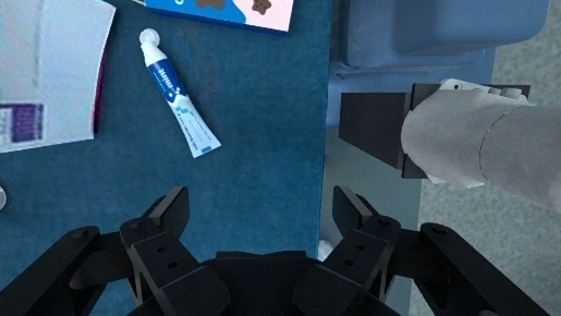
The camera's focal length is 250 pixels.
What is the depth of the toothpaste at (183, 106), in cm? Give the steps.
Real span: about 21.9 cm
Edges: (144, 30), (207, 151)
Apparent span = sqrt((207 - 144)^2 + (151 - 30)^2) = 136 px
Depth = focal length * real span / apparent span = 250 * 21.9 / 136 = 40.3 cm
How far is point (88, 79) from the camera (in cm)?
37.5
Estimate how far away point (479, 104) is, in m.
0.339
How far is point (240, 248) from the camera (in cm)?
47.3
